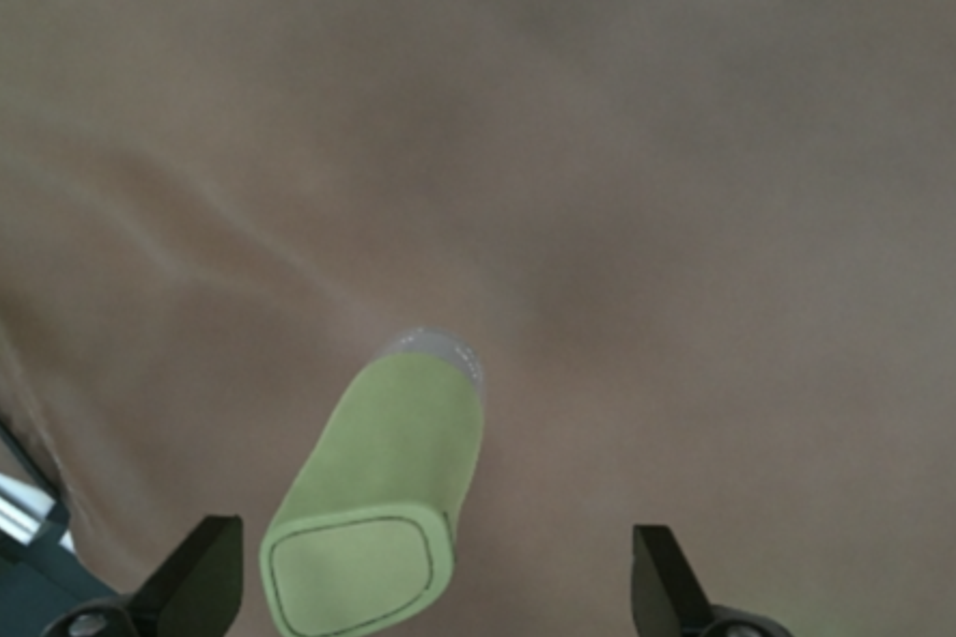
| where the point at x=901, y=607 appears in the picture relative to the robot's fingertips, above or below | below |
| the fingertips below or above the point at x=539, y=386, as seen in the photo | below |
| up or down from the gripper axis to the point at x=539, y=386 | down |
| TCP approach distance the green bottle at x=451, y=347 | 216 millimetres |
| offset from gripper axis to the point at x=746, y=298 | 166 millimetres to the right, 19 millimetres up |
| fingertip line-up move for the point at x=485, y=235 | 6 millimetres to the right, 57 millimetres up |
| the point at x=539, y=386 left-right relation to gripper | right |
